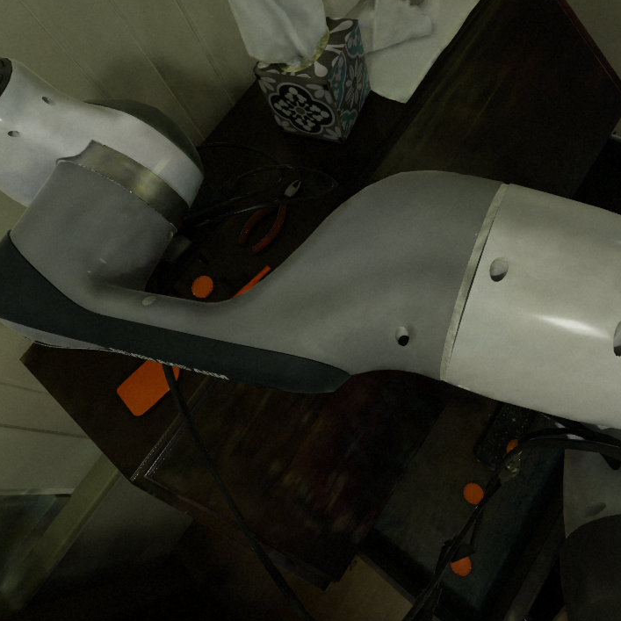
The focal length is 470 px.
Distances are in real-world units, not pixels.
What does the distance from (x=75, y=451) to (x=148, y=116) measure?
834 millimetres

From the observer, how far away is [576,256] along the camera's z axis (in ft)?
0.639

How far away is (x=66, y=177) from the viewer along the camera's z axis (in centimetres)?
30.2

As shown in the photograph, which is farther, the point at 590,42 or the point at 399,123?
the point at 590,42

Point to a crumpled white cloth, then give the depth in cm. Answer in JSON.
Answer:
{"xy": [386, 25], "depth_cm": 71.6}

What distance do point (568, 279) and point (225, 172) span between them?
62.0 centimetres

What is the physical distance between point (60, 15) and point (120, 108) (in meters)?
0.320

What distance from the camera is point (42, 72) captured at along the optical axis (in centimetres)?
53.0

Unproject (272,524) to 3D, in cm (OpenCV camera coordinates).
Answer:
(-5.2, 28.7, 68.1)

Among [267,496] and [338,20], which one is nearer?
[338,20]

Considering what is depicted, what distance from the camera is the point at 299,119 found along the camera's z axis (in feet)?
2.190

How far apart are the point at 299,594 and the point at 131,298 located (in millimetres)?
1477

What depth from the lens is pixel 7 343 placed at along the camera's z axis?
0.700 meters

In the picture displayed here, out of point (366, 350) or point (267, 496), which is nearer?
point (366, 350)

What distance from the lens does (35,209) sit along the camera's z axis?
0.300 meters

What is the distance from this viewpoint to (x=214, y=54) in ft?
2.323

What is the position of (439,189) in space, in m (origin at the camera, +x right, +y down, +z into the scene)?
(0.062, -0.059, 0.225)

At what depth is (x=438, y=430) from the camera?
882 millimetres
